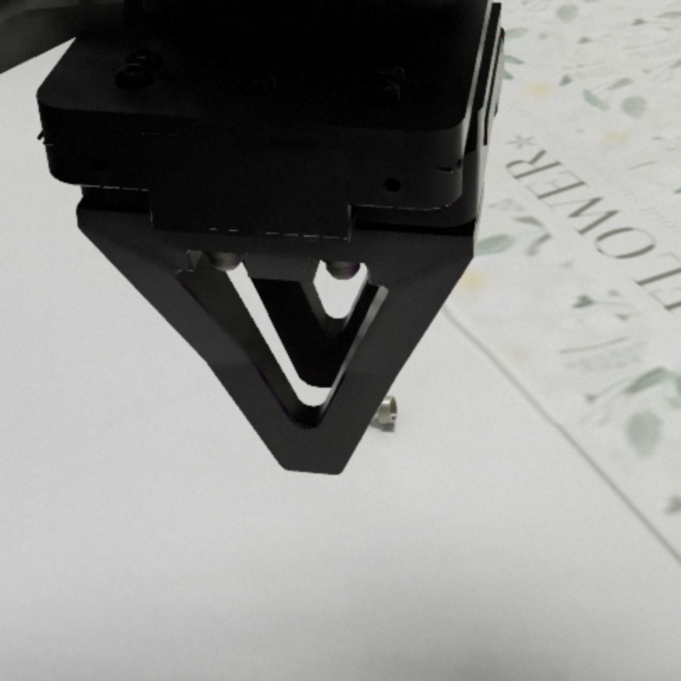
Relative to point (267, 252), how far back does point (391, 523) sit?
153 millimeters
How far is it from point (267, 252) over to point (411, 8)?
47 millimeters
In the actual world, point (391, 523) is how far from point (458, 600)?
36 millimeters
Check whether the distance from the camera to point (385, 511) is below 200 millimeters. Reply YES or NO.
NO
